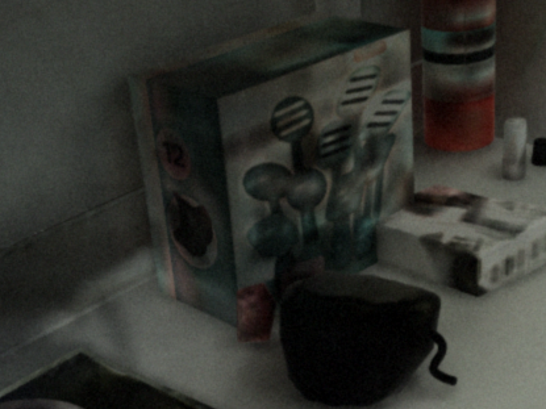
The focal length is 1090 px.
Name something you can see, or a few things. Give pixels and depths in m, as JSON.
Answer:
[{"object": "whitish cylinder", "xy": [516, 134], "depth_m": 1.312}, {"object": "black container", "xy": [330, 342], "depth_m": 0.910}, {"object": "cardboard box", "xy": [215, 154], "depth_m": 1.002}, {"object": "white carton", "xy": [428, 242], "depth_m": 1.106}]

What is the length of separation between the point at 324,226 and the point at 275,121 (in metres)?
0.136

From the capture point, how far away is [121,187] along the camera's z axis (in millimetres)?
1150

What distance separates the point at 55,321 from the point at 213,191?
22.7 cm

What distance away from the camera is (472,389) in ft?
3.072

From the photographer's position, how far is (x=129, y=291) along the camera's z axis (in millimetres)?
1166

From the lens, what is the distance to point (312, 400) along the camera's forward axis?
3.047ft

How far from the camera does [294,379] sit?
93.4 cm

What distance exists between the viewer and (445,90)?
1406 millimetres

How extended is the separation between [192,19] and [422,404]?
0.493 meters

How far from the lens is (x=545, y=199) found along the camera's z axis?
1.281 m

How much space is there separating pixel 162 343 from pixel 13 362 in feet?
0.476

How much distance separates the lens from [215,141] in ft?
3.264

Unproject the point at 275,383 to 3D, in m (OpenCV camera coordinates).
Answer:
(0.002, 0.162, 0.975)

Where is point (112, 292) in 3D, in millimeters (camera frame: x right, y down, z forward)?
(-170, 94, 1154)
